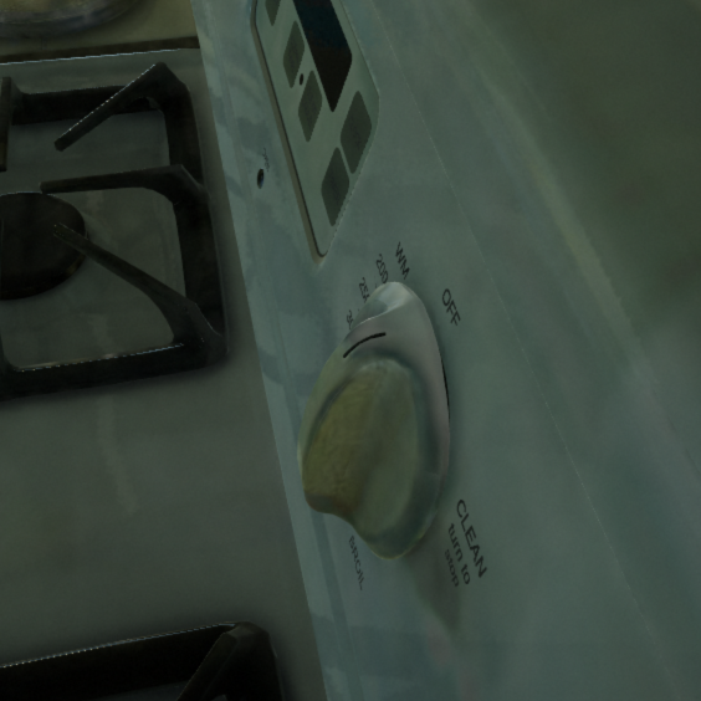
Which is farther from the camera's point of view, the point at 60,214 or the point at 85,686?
the point at 60,214

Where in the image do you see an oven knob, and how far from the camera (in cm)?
[384,384], 17.6 cm

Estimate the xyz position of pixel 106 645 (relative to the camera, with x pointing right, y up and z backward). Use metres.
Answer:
(-0.097, -0.118, -0.348)

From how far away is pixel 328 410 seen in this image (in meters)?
0.179

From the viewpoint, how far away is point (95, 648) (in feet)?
1.138

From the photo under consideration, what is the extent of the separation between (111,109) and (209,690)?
1.230 feet

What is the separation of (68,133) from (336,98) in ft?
1.095

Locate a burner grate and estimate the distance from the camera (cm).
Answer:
(241, 653), 33.5 cm

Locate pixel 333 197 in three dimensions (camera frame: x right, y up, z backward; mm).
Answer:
(-5, 43, -247)

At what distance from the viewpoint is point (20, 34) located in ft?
2.072

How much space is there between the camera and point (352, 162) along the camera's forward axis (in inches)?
9.25

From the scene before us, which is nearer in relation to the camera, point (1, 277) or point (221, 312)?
point (221, 312)

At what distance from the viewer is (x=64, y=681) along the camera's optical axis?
339mm

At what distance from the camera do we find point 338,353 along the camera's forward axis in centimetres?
18.0

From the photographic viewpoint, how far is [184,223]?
0.516 metres

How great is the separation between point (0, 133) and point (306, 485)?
0.430 meters

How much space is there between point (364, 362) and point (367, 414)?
0.045ft

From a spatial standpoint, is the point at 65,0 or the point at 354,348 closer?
the point at 354,348

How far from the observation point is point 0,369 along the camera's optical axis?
431mm
